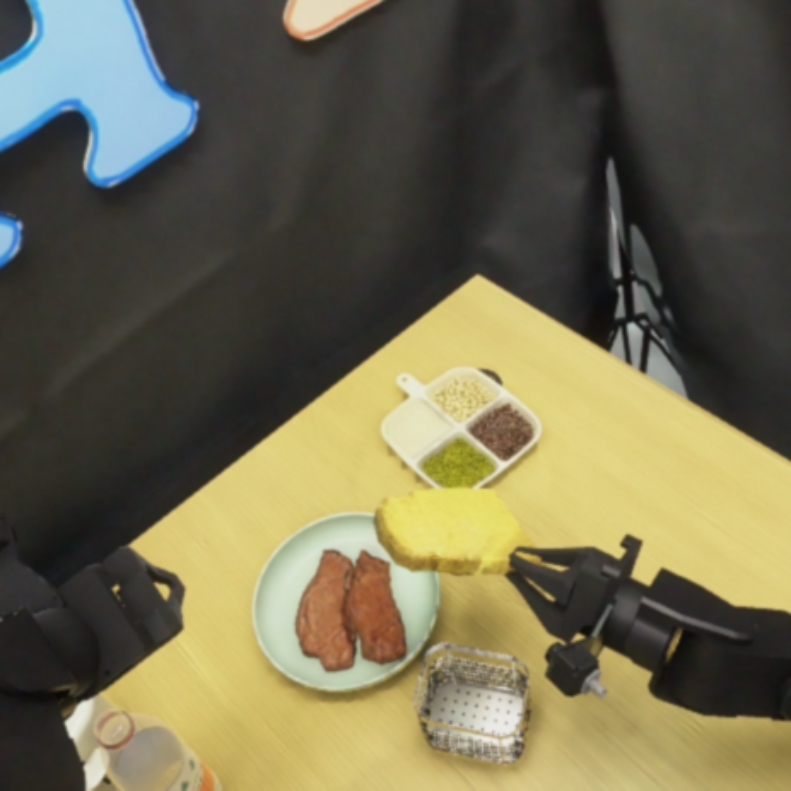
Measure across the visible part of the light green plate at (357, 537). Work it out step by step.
Physical size ≈ 20.1 cm
Edge pixels: (277, 548), (406, 664)
Size in pixels = √((406 - 277)² + (664 - 548)²) = 173 px
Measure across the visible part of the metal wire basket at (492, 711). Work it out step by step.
Physical size ≈ 10.9 cm
Edge pixels: (462, 758), (483, 651)
Size in pixels = √((483 - 462)² + (758 - 651)²) = 109 px
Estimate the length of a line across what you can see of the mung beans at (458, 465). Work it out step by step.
Physical size ≈ 6.2 cm
Edge pixels: (439, 481), (477, 451)
Size in pixels = √((477 - 439)² + (481 - 451)²) = 48 px
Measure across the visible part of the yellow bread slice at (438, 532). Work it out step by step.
Physical size ≈ 12.8 cm
Edge pixels: (375, 532), (524, 532)
Size in pixels = 524 - 375 = 149 px
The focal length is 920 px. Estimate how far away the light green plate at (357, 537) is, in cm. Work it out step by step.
Distance from the camera = focal length · physical size / size in pixels = 920 · 20.1 / 173 = 106.9 cm
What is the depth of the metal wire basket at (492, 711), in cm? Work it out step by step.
Distance from the camera = focal length · physical size / size in pixels = 920 · 10.9 / 109 = 92.0 cm
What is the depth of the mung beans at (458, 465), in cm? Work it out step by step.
Distance from the camera = focal length · physical size / size in pixels = 920 · 6.2 / 48 = 118.8 cm
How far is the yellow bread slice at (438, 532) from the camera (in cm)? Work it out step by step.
Distance from the camera = focal length · physical size / size in pixels = 920 · 12.8 / 149 = 79.0 cm
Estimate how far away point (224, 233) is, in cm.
113.8
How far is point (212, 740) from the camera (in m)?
0.94
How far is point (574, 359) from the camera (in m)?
1.20
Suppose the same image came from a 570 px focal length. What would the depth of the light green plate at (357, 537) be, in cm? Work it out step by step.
Distance from the camera = focal length · physical size / size in pixels = 570 · 20.1 / 173 = 66.2 cm
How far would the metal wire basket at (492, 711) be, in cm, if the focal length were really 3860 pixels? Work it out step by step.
Distance from the camera = focal length · physical size / size in pixels = 3860 · 10.9 / 109 = 386.0 cm
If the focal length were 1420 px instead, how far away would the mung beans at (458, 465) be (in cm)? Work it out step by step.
Distance from the camera = focal length · physical size / size in pixels = 1420 · 6.2 / 48 = 183.4 cm
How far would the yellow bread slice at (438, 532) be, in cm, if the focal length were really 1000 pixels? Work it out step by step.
Distance from the camera = focal length · physical size / size in pixels = 1000 · 12.8 / 149 = 85.9 cm
